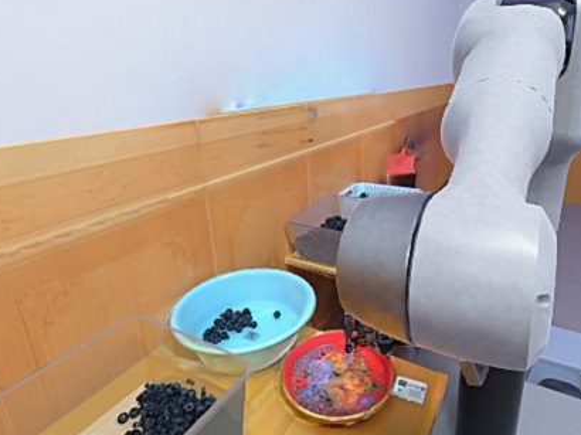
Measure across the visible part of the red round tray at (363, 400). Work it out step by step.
Actual size: about 21.0 cm
Opposite edges: (288, 352), (381, 403)
Size in the image = sqrt((381 - 288)^2 + (403 - 352)^2) = 106 px
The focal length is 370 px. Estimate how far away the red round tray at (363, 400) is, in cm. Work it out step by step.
Depth = focal length * actual size / size in the image = 370 * 21.0 / 106 = 73.3 cm
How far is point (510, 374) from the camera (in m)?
0.725
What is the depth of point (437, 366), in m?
1.070
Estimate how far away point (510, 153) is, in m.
0.225
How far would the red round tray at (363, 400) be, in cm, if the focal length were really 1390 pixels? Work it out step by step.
Depth = focal length * actual size / size in the image = 1390 * 21.0 / 106 = 275.4 cm
